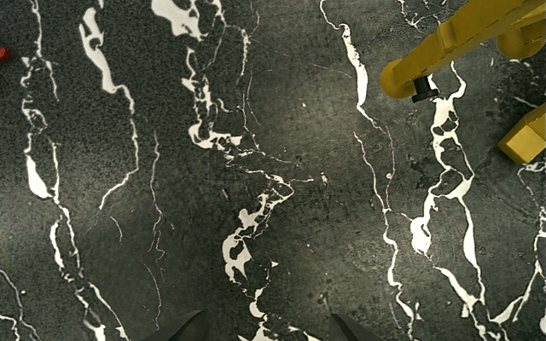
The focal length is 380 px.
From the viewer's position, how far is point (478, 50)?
8.62 inches

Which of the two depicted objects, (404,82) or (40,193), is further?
(40,193)

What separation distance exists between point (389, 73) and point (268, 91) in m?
0.072

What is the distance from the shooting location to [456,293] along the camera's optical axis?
0.216 m

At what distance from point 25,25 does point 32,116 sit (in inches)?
2.17

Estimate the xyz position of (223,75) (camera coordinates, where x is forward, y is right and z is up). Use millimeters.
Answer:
(222, -29, 56)

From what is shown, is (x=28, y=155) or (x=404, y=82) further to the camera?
(x=28, y=155)

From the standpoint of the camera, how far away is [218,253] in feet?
0.722

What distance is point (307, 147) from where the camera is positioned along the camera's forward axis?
0.722ft

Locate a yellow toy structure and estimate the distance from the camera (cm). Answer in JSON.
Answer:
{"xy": [504, 16], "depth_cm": 9.6}

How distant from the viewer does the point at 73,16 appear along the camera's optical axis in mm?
225

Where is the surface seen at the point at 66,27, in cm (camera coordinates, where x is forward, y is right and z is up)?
(22.5, -12.3, 8.5)

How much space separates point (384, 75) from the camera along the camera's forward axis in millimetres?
181

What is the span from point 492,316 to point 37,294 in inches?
10.42

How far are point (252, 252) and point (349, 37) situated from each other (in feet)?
0.452

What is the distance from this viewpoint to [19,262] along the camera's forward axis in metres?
0.223

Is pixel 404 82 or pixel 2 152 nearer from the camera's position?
pixel 404 82

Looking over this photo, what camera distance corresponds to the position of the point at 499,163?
0.713 ft
